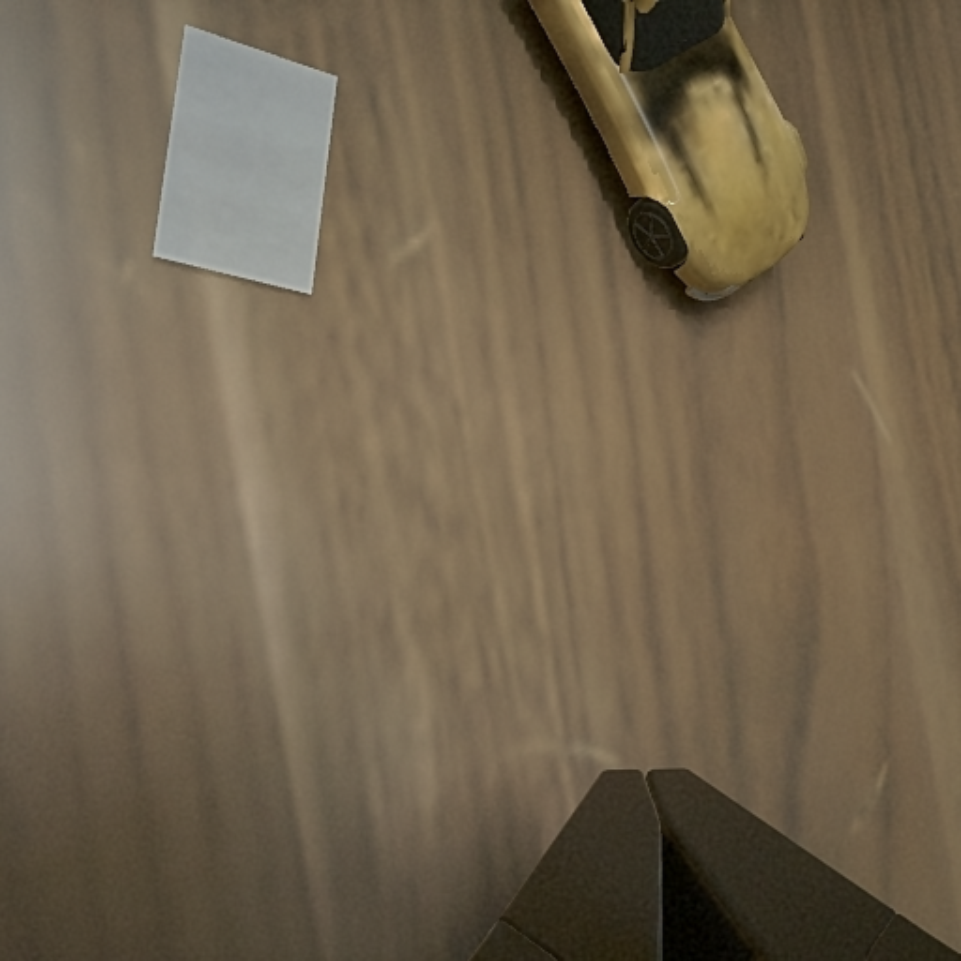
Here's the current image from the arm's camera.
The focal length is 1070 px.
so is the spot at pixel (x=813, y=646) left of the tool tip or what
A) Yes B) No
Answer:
B)
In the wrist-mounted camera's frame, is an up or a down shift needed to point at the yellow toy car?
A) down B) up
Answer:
B)
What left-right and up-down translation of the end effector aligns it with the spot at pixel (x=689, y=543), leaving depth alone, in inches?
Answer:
0.5 in to the right / 0.5 in up.
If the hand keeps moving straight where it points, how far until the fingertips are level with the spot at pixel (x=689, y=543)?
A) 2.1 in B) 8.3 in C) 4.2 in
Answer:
A)
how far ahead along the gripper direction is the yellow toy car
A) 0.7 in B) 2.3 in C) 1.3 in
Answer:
B)
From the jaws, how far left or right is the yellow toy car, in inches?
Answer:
0.6 in to the right.
